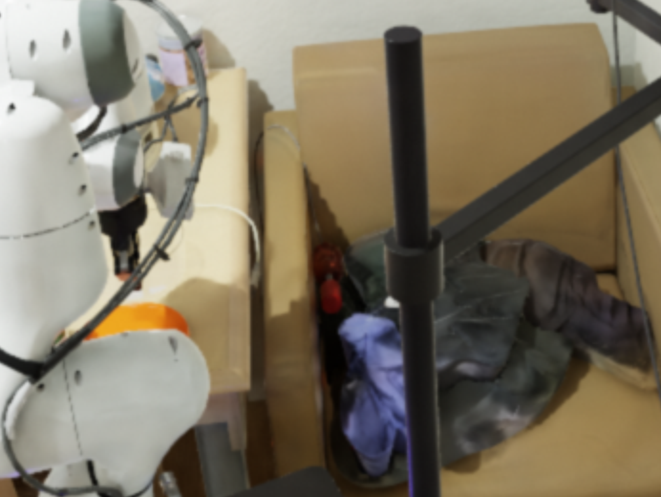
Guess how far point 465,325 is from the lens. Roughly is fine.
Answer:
It's 2.2 m away.
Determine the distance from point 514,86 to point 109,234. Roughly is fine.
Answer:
Approximately 0.9 m.
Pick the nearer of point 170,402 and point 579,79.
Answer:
I'd say point 170,402.
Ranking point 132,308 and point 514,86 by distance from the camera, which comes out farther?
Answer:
Farther: point 514,86
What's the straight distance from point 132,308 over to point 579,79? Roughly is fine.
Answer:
Looks like 0.9 m.
